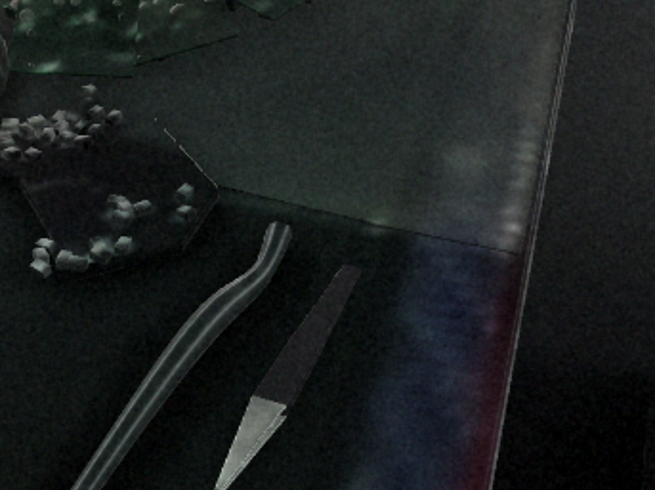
Could you work out the distance between the dark flat tray at pixel 121,174 and the thin metal rod at pixel 195,340? Answer: 10.9 cm
Based on this photo, what's the distance between the point at 612,109 and the dark green speckled board at pixel 75,10? Answer: 149.3 cm
Need depth of the thin metal rod at pixel 195,340 from the camera. Answer: 48.8 cm
As seen in the photo, which lies farther from the camera: the dark green speckled board at pixel 75,10 or the point at 615,286? Answer: the point at 615,286
Depth of the dark flat tray at pixel 121,174 from the viewer? Answer: 57.0 cm
I wonder if the point at 464,485 is further away from the camera than the point at 612,109. Answer: no
Please tell me the depth of the point at 579,382 as seen from the camera. Answer: 159.3 cm
